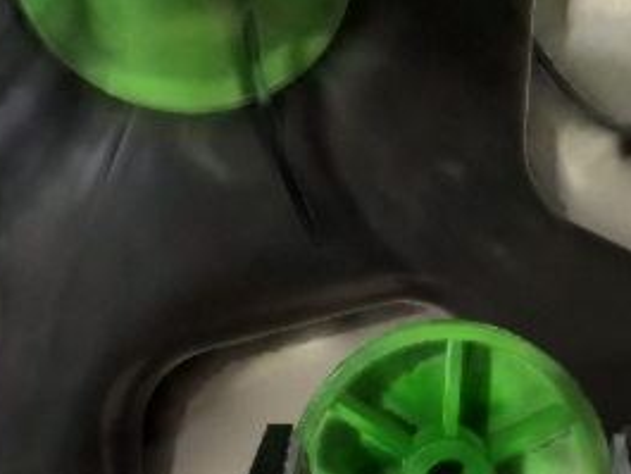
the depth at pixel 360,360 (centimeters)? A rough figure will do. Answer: 11 cm
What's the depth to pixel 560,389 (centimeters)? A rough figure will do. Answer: 10 cm
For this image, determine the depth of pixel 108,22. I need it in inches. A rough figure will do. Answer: 8 in
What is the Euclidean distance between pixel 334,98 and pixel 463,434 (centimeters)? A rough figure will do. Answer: 12 cm
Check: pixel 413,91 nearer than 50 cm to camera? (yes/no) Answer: yes
